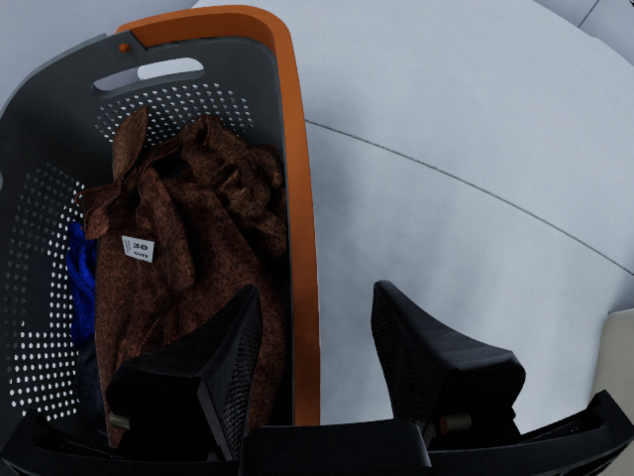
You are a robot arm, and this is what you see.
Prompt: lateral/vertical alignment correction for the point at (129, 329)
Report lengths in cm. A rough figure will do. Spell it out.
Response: Left fourteen centimetres / down seven centimetres

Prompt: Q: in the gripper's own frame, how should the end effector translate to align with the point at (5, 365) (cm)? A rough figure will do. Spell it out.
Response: Left twenty-six centimetres / down nine centimetres

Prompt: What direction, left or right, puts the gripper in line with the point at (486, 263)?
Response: Right

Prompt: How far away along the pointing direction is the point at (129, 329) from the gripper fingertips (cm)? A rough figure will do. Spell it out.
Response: Six centimetres

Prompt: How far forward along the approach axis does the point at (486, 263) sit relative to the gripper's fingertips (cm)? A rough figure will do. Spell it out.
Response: Seventeen centimetres

